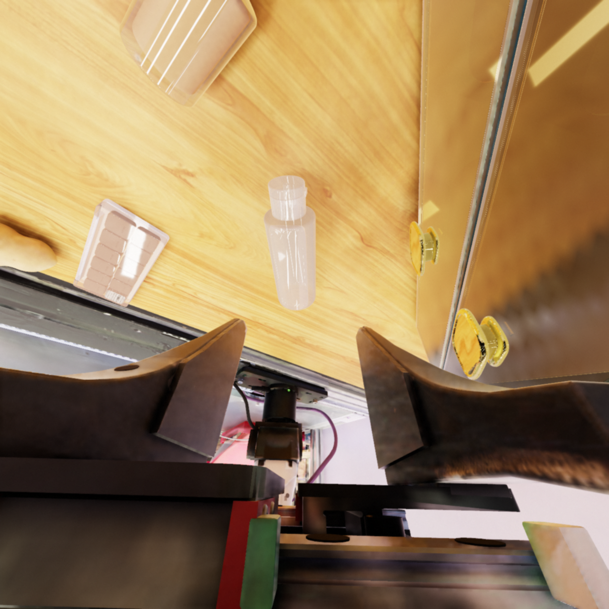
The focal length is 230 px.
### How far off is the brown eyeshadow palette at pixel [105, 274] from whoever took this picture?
Maybe 23.9 cm.

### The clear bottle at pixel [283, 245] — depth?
Depth: 17.5 cm.

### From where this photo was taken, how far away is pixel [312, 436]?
It's 74.8 cm away.

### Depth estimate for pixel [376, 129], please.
Around 15.2 cm.

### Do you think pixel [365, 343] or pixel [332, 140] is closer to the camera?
Pretty sure it's pixel [365, 343].

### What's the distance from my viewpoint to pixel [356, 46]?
The camera is 12.4 cm from pixel [356, 46].

